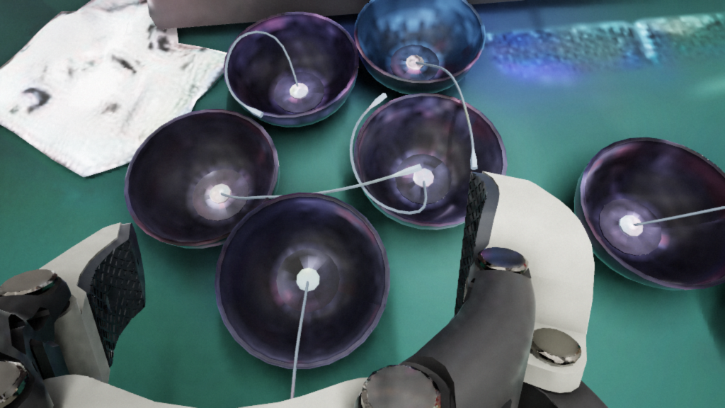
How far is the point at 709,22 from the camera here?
273 millimetres

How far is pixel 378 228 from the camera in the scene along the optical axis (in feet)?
0.719

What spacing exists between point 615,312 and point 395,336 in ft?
0.371

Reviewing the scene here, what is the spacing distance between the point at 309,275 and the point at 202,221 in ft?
0.230

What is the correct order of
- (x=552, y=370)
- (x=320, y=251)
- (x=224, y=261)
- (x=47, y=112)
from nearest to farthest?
(x=552, y=370) < (x=224, y=261) < (x=320, y=251) < (x=47, y=112)

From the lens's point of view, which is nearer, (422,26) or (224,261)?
(224,261)

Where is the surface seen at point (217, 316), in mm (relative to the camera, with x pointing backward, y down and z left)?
(-202, 58, 75)

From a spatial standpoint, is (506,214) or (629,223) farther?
(629,223)

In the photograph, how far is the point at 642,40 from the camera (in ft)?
0.880

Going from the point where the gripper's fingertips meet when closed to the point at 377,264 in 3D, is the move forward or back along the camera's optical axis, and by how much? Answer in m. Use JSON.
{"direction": "forward", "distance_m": 0.064}

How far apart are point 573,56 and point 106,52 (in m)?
0.318

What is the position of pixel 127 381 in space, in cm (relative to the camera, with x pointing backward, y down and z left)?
(-19.1, 8.7, 11.5)

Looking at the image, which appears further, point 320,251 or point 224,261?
point 320,251

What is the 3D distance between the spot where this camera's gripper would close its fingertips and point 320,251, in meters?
0.083

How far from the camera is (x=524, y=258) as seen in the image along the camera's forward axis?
0.063m

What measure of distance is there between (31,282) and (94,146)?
0.210 metres

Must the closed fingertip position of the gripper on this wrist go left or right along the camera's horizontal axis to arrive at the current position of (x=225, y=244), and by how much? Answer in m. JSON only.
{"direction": "left", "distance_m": 0.045}

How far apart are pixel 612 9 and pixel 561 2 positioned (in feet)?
0.117

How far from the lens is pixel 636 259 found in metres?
0.204

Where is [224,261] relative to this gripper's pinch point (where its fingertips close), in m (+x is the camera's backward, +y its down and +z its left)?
(-0.052, 0.017, 0.046)

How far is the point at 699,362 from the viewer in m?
0.189

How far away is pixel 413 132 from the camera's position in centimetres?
23.0

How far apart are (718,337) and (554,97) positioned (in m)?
0.156

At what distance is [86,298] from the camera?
78mm

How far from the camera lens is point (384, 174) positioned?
224mm

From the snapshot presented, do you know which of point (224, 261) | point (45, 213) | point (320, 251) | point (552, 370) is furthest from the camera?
point (45, 213)

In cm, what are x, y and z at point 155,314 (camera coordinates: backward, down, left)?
(-20.3, 5.7, 10.8)
